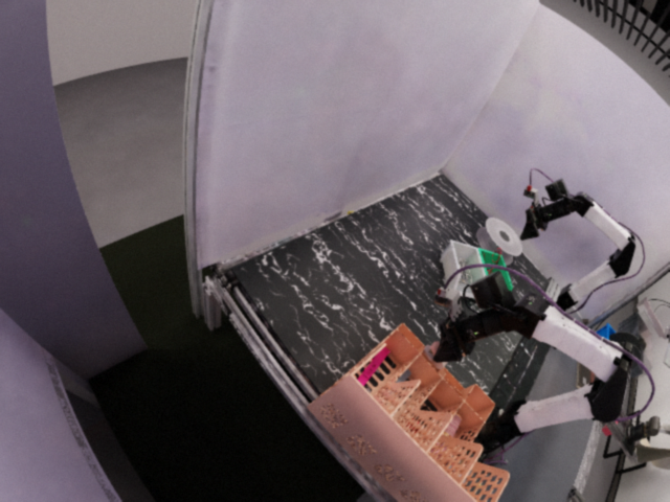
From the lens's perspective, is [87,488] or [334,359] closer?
[87,488]

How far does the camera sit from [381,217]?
107.5cm

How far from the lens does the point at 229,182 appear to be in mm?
590

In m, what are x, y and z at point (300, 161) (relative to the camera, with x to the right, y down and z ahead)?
(-0.075, -0.199, 0.684)

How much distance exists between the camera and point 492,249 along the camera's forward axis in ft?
3.876

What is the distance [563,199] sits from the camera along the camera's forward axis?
0.863 m

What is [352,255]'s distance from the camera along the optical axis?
0.925 metres

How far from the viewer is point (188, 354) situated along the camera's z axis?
87.6 cm

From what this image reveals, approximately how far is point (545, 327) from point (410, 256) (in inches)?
21.88

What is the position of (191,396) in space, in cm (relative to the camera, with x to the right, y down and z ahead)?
(-42.2, 42.8, 79.9)

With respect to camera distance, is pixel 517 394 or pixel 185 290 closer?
pixel 517 394

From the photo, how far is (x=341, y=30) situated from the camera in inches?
17.88

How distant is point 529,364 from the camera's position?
2.888ft

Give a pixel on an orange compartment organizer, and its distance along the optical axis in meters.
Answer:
(401, 474), 0.453 meters

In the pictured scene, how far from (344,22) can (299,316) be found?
635 mm

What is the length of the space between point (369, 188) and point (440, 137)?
374mm

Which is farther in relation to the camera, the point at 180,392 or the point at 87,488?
the point at 180,392

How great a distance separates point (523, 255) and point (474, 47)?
35.76 inches
